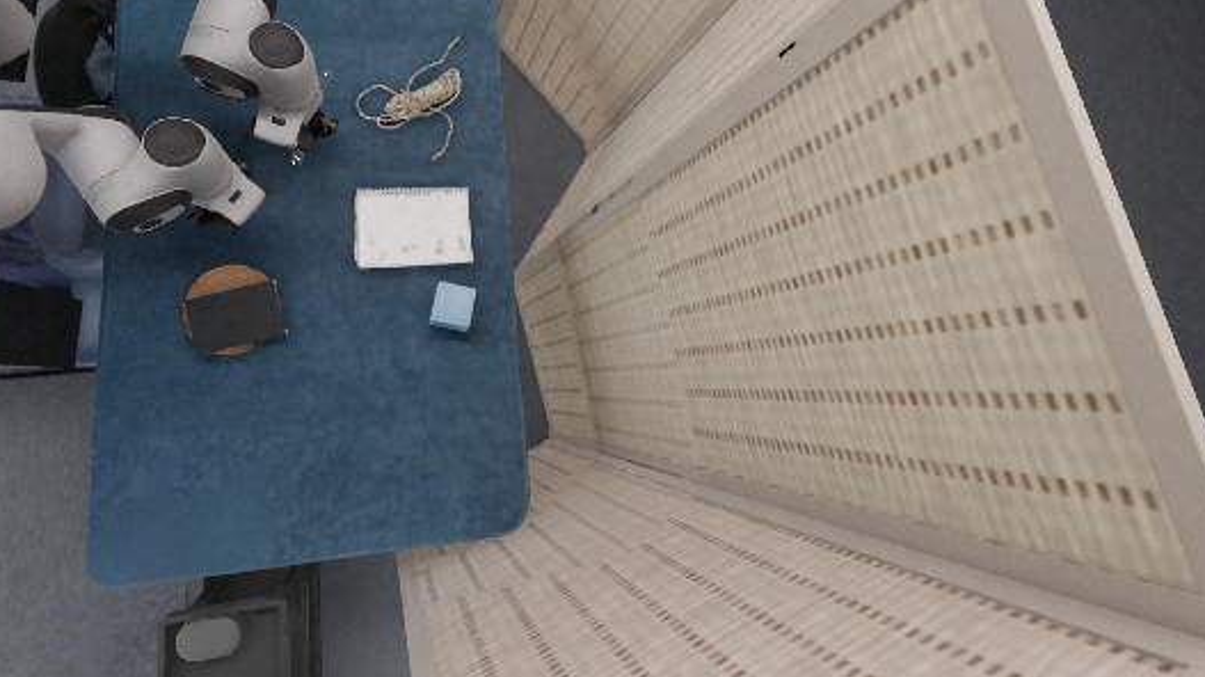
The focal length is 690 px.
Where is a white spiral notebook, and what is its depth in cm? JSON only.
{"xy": [424, 239], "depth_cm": 130.4}
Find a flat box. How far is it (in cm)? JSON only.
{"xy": [252, 323], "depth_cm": 118.5}
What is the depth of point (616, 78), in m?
1.838
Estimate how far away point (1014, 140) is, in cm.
48.7
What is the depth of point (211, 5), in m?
0.965
